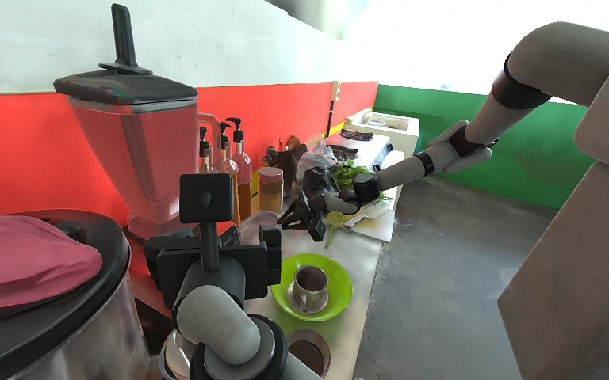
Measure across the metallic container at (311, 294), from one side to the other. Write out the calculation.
Real size ≈ 9.2 cm
Edges: (288, 290), (327, 290)
Size in the image = 327 − 288 = 39 px
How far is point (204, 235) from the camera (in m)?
0.196
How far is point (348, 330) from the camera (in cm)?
47.5
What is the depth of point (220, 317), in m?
0.147
